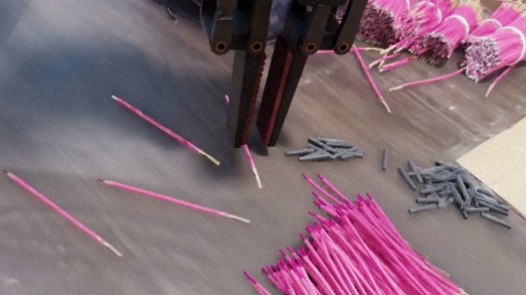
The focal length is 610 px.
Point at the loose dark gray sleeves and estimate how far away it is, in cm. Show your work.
Pixel: (443, 176)
Endpoints: (405, 173), (510, 208)
Apparent size = √((510 - 405)² + (208 - 173)²) = 111 px
Actual size ≈ 6.8 cm
Depth = focal length · actual size / apparent size = 610 · 6.8 / 111 = 37.4 cm
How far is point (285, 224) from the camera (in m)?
0.358
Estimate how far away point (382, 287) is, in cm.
31.5
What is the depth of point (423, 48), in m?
0.523
